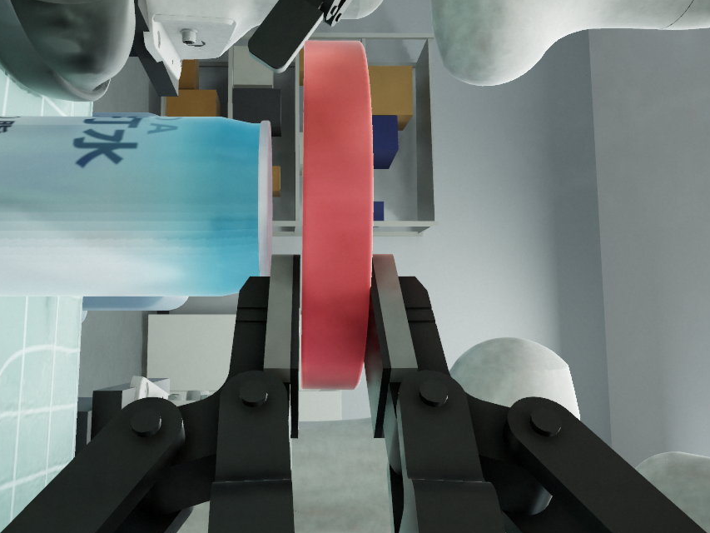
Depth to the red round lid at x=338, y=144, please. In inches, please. Looks like 5.3 in.
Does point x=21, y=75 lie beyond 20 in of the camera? No.
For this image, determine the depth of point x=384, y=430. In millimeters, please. Around 130 mm.
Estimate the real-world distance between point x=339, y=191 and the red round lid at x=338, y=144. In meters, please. 0.010 m or so.
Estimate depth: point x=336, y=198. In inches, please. Looks like 5.2 in.
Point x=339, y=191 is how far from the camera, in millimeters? Estimated at 132 mm.
